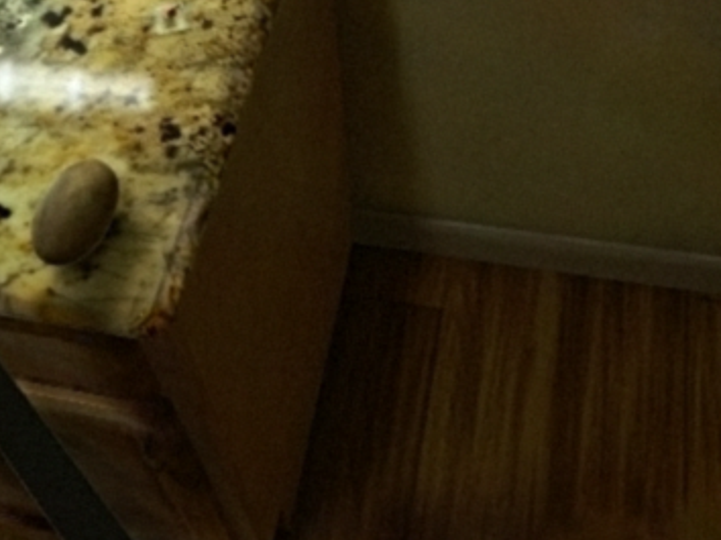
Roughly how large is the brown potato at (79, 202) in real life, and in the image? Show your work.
Actual size ≈ 8.2 cm
Opposite edges: (44, 262), (104, 163)
Apparent size = √((104 - 44)² + (262 - 163)²) = 116 px
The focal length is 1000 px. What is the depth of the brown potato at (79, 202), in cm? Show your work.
Depth = focal length · actual size / apparent size = 1000 · 8.2 / 116 = 70.7 cm
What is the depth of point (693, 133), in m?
1.350
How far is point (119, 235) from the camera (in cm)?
72.7
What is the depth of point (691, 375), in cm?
154.1
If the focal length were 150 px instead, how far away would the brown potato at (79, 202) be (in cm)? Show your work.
Depth = focal length · actual size / apparent size = 150 · 8.2 / 116 = 10.6 cm
